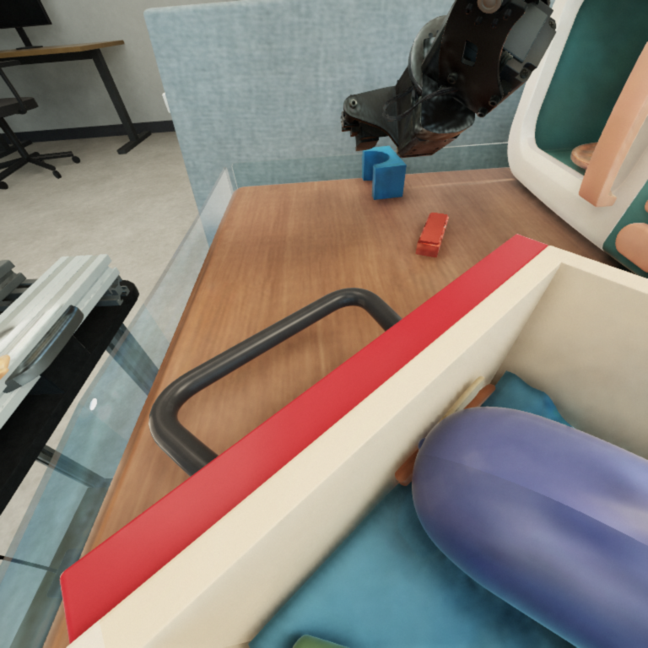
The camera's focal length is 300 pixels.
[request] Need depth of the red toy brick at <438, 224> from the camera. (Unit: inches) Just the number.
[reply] 9.1
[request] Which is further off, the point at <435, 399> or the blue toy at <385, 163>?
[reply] blue toy at <385, 163>
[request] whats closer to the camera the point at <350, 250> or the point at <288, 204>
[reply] point at <350, 250>
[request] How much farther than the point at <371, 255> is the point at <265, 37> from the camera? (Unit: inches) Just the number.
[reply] 2.8
